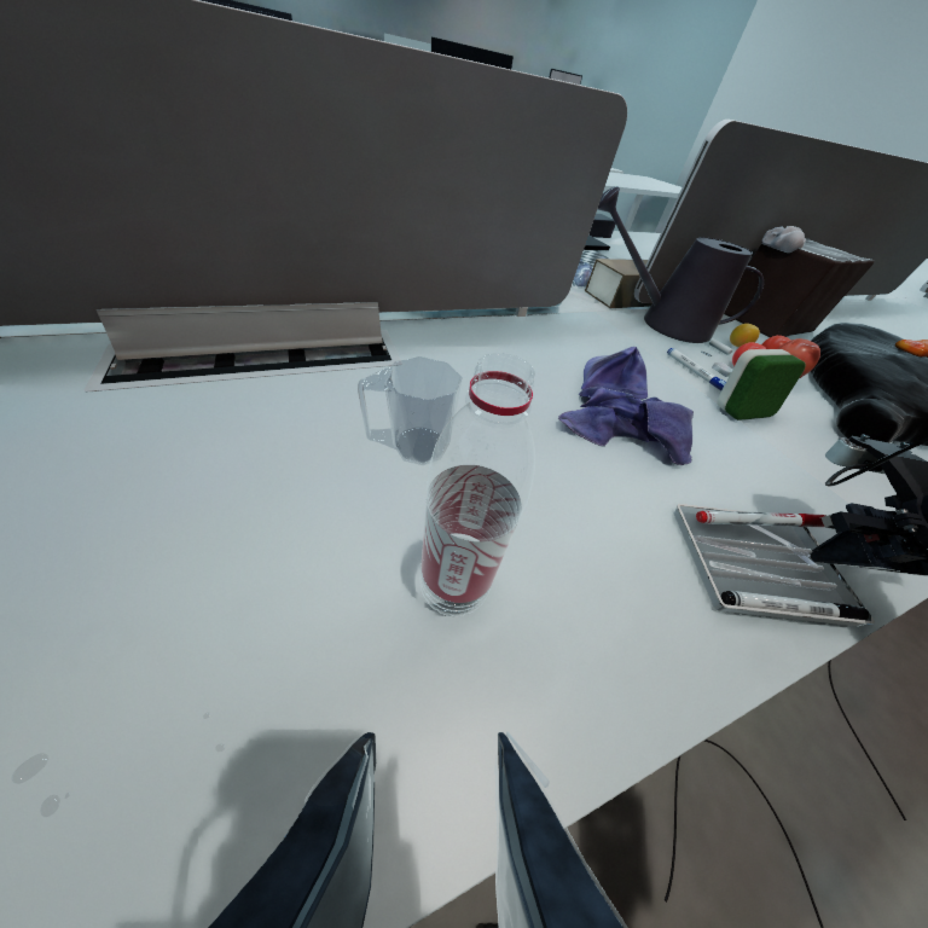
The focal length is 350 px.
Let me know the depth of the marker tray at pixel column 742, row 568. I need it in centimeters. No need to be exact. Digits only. 37
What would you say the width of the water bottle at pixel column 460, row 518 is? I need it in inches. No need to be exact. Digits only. 2
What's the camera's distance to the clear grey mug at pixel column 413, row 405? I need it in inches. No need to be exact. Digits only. 14
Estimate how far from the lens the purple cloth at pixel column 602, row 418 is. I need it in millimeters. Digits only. 486
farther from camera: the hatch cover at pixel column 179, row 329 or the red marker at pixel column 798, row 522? hatch cover
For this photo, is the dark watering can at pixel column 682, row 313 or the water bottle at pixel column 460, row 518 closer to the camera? water bottle
